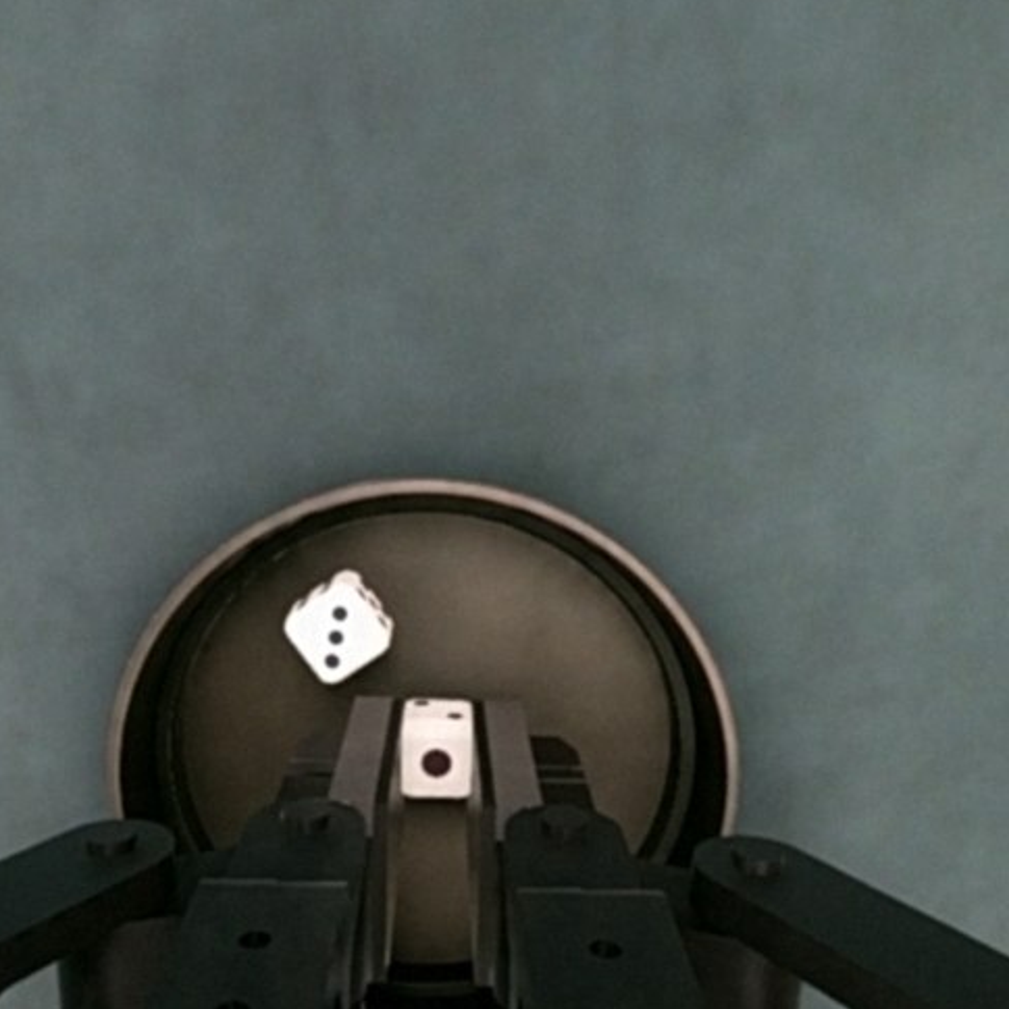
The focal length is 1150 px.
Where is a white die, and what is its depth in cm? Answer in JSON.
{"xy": [321, 631], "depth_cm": 14.9}
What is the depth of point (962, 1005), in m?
0.09
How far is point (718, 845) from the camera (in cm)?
11.4
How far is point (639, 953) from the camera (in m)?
0.09
